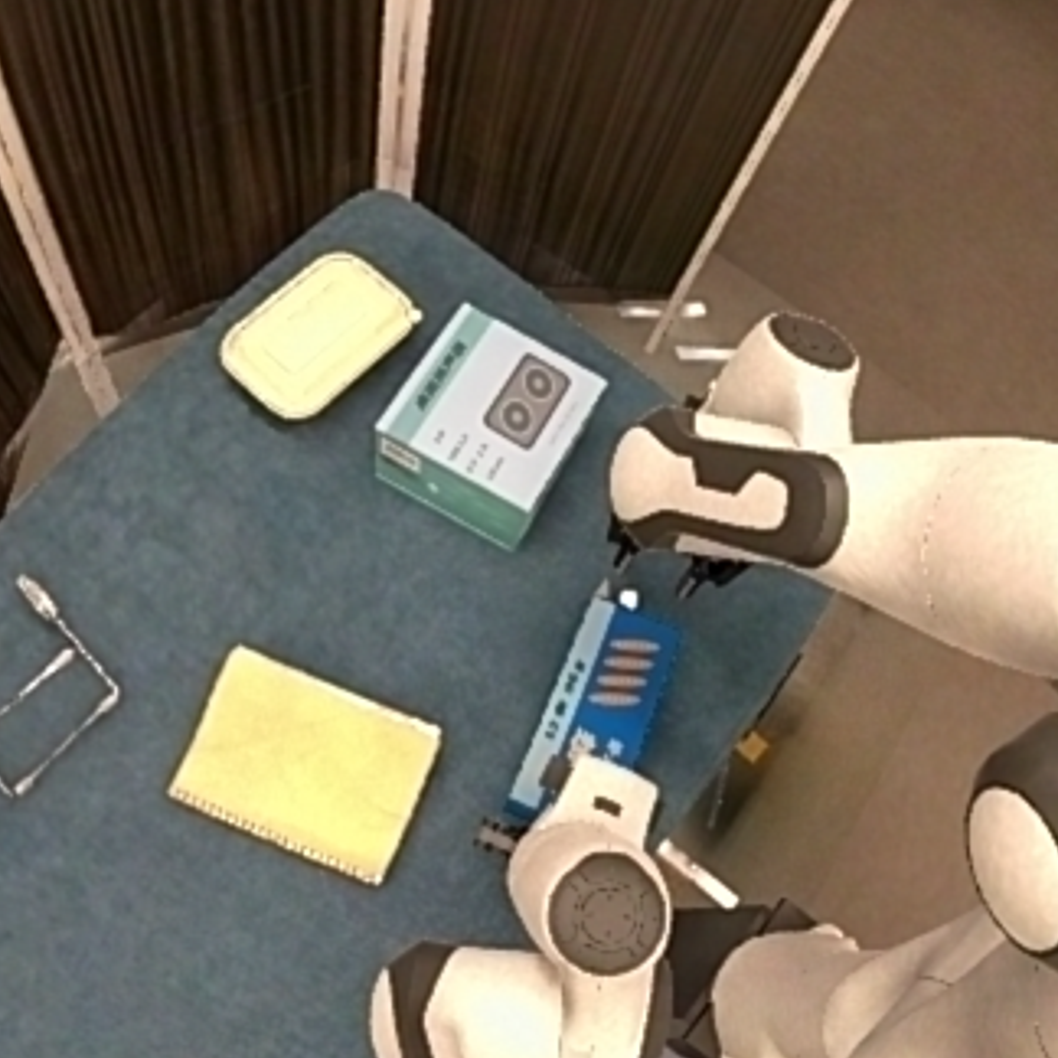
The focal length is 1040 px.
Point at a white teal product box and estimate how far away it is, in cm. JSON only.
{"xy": [475, 403], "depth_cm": 98.3}
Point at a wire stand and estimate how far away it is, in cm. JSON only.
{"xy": [40, 602], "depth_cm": 85.8}
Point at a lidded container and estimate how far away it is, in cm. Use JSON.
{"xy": [302, 321], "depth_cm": 99.6}
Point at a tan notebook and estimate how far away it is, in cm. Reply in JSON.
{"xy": [282, 729], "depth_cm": 90.8}
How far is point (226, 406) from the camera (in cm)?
100.9
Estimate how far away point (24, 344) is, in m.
1.273
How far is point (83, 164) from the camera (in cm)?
114.5
